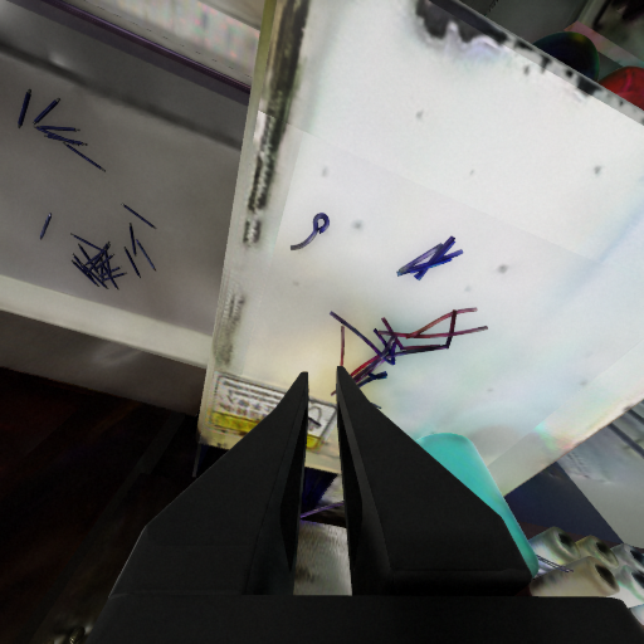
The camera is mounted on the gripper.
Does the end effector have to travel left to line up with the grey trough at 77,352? Yes.
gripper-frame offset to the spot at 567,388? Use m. In the end effector's own frame, reaching the spot at 567,388 takes a move of 0.148 meters to the right, 0.031 meters down and 0.025 meters forward.
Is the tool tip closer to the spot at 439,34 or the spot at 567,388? The spot at 439,34 is the nearer one.
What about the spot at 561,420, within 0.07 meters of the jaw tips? No.
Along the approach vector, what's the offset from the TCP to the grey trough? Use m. Looks like 0.065 meters.
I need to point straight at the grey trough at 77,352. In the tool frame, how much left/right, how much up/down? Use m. Move 0.186 meters to the left and 0.035 meters down.
